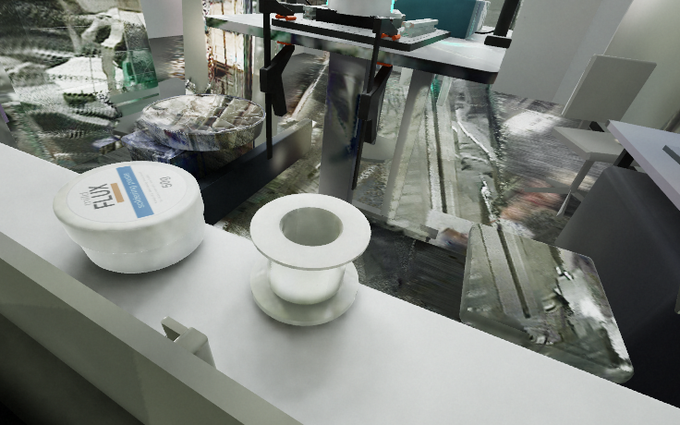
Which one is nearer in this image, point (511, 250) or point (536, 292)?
point (536, 292)

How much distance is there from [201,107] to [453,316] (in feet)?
5.696

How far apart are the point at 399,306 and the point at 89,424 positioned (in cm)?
11.8

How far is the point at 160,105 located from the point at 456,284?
6.102 feet

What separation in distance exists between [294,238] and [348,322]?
0.047 m

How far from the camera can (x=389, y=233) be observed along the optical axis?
1.888m

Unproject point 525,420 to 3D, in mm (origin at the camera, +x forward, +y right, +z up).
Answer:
(117, 68, -76)

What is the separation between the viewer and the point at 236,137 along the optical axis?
1.555 m

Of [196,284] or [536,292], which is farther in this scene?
[536,292]

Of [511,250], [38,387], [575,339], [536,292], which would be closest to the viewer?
[38,387]

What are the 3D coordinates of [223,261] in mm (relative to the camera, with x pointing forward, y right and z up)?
(162, -60, -26)

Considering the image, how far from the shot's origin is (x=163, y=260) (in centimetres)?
14.9

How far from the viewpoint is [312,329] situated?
137mm

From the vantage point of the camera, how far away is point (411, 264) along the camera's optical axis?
1693 millimetres

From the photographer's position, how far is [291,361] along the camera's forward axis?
124mm

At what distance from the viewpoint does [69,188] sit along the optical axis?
14.6 cm

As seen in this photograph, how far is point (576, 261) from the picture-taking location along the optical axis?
3.514ft
